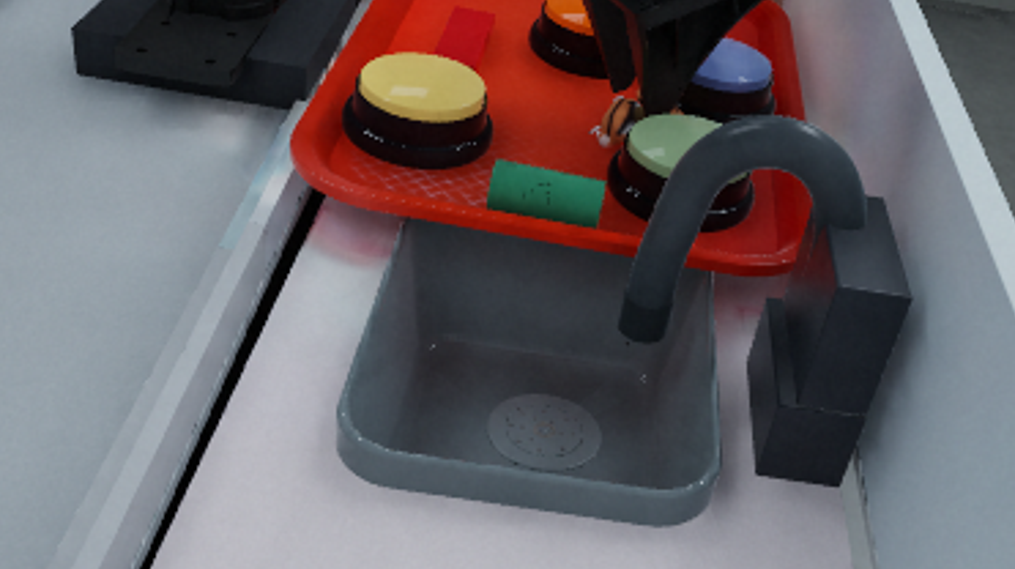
Query: would the yellow button at column 406, row 121 be more than 4 centimetres across
(Y/N)
Result: Y
Query: Estimate how far from the lens the yellow button at column 406, row 121 is.
Result: approx. 63.5 centimetres
Query: distance from camera to the green cylinder block at column 556, row 198?
Result: approx. 61.0 centimetres
